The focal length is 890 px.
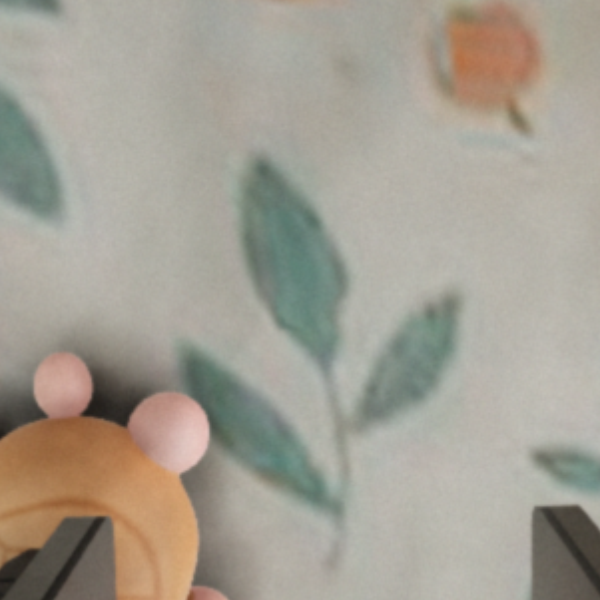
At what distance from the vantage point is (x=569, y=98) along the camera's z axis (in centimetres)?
17.9

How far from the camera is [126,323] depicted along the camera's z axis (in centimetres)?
18.5

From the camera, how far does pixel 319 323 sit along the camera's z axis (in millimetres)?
185

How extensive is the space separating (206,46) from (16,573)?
0.103 m

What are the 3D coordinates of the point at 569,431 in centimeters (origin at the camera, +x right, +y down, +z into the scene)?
(5.6, 2.7, 18.7)

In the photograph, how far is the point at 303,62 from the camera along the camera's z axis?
0.586ft

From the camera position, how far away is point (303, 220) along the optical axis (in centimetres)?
18.2

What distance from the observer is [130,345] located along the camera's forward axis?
186mm

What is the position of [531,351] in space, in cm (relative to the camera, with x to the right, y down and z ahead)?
(4.8, 1.1, 18.5)

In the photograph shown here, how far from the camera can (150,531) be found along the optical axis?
0.547ft

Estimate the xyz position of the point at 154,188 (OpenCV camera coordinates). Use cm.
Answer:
(-3.0, -2.3, 18.2)

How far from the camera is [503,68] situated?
0.584 feet

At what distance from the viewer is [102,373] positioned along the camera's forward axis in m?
0.187

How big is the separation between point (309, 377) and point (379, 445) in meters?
0.020
